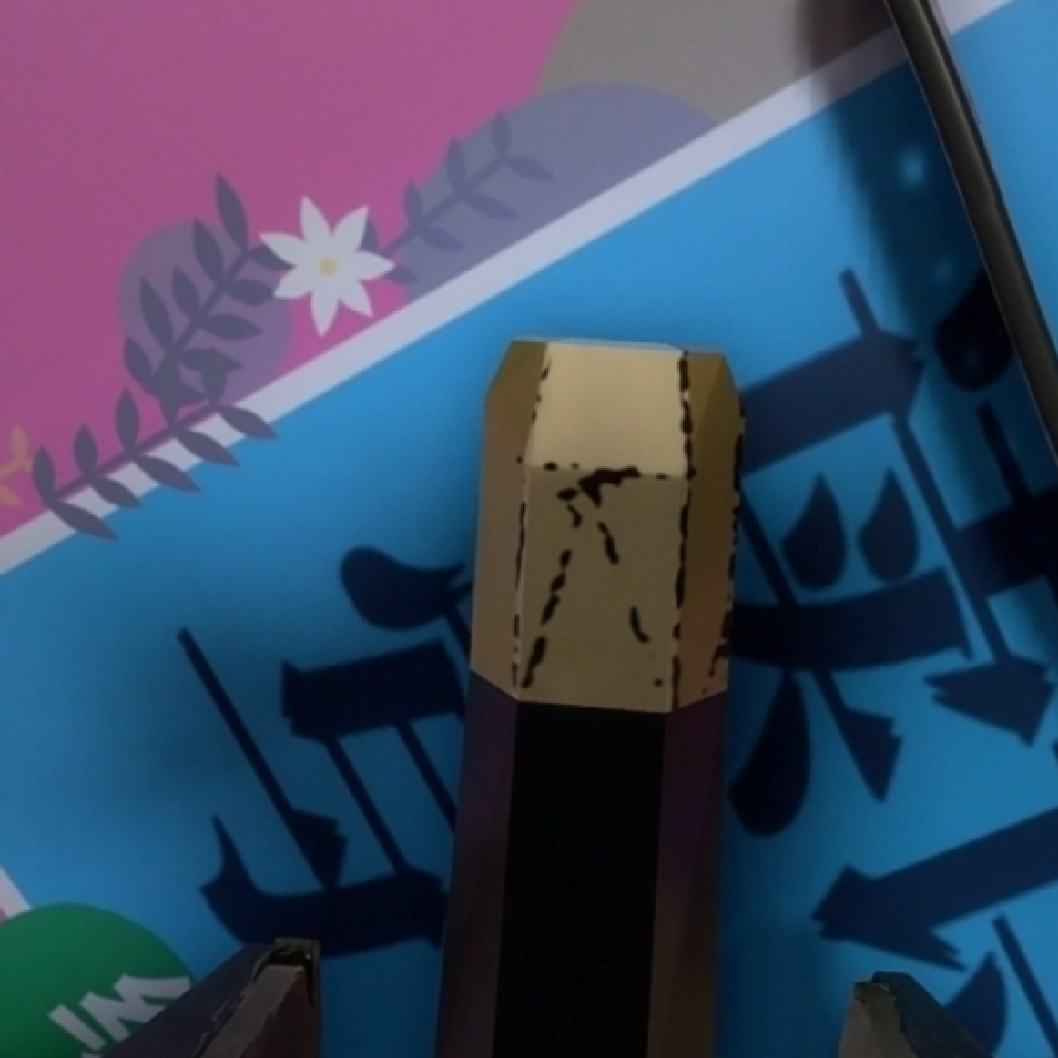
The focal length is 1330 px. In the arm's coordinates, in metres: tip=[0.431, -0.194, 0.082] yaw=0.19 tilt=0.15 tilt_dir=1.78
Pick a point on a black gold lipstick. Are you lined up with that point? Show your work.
Black gold lipstick: at (570, 727)
Going straight down, the gripper lands at: (577, 997)
Offset right in the picture ≈ -0.002 m
Offset up in the picture ≈ 0.021 m
Picture right, in the arm's axes = (cos(yaw), sin(yaw)) = (cos(0.19), sin(0.19)) = (0.982, 0.189)
Picture up, in the arm's axes = (-sin(yaw), cos(yaw)) = (-0.189, 0.982)
Move = offset right × picture right + offset up × picture up = -0.002 × (0.982, 0.189) + 0.021 × (-0.189, 0.982) = (-0.006, 0.020) m
New position = tip + move = (0.431, -0.194) + (-0.006, 0.020) = (0.425, -0.174) m
Length of the move = √((-0.006)² + 0.020²) = 0.021 m
Lined up (within 0.02 m)? 0.021 ≥ 0.02, so no
